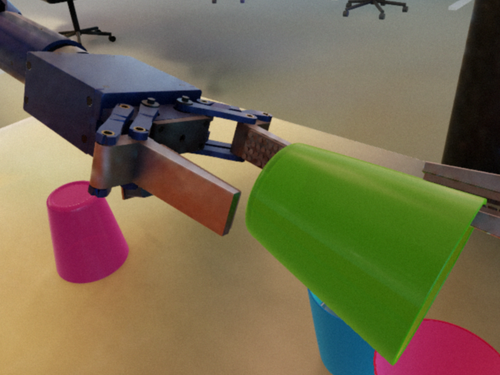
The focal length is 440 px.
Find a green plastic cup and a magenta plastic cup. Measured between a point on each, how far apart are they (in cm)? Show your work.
Green plastic cup: pixel (388, 231), depth ≈ 16.0 cm
Magenta plastic cup: pixel (87, 230), depth ≈ 42.8 cm
Offset in the image plane ≈ 20.4 cm
Depth offset = 42.8 − 16.0 = 26.8 cm
Straight-line distance = √(offset in the image plane² + depth offset²) = √(20.4² + 26.8²) = 33.7 cm
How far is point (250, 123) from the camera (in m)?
0.282
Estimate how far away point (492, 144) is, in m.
0.601
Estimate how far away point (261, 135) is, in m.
0.272
